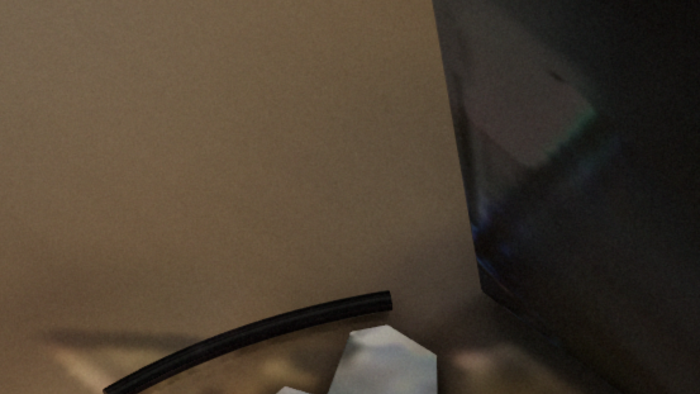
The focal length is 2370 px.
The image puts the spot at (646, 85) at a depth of 48.4 cm.
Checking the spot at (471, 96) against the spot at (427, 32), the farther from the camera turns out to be the spot at (427, 32).
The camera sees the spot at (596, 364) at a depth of 64.8 cm.
